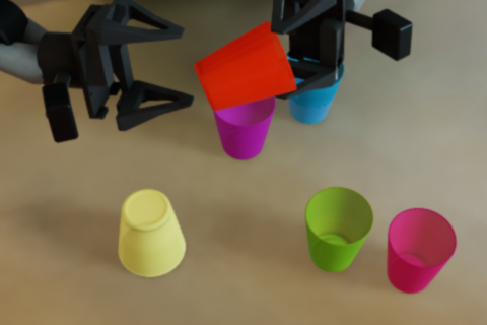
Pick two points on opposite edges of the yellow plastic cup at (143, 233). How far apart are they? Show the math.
Physical size ≈ 6.9 cm
Edges: (119, 233), (181, 233)
Size in pixels = 181 − 119 = 62 px
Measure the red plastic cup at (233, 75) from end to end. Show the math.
Physical size ≈ 8.9 cm
Edges: (203, 89), (285, 53)
Size in pixels = √((285 − 203)² + (89 − 53)²) = 90 px
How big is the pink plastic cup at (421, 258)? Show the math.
Physical size ≈ 9.9 cm
Edges: (420, 291), (423, 208)
Size in pixels = √((423 − 420)² + (291 − 208)²) = 83 px
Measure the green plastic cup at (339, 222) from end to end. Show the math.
Physical size ≈ 10.0 cm
Edges: (339, 187), (339, 270)
Size in pixels = 270 − 187 = 83 px
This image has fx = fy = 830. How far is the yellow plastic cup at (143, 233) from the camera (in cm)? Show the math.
Depth = focal length × physical size / size in pixels = 830 × 6.9 / 62 = 92.4 cm
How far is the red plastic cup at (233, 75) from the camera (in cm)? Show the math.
Depth = focal length × physical size / size in pixels = 830 × 8.9 / 90 = 82.1 cm
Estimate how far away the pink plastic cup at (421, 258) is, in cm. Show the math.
Depth = focal length × physical size / size in pixels = 830 × 9.9 / 83 = 99.0 cm
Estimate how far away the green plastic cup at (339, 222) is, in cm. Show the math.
Depth = focal length × physical size / size in pixels = 830 × 10.0 / 83 = 100.0 cm
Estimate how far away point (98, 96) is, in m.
0.859
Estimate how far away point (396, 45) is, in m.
0.874
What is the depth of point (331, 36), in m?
0.888
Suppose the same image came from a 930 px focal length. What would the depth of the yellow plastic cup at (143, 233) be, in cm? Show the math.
Depth = focal length × physical size / size in pixels = 930 × 6.9 / 62 = 103.5 cm
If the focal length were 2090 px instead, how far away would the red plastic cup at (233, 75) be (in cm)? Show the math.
Depth = focal length × physical size / size in pixels = 2090 × 8.9 / 90 = 206.7 cm
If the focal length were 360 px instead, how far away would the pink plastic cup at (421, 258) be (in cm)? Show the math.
Depth = focal length × physical size / size in pixels = 360 × 9.9 / 83 = 42.9 cm
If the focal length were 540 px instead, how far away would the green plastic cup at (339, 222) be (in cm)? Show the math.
Depth = focal length × physical size / size in pixels = 540 × 10.0 / 83 = 65.1 cm
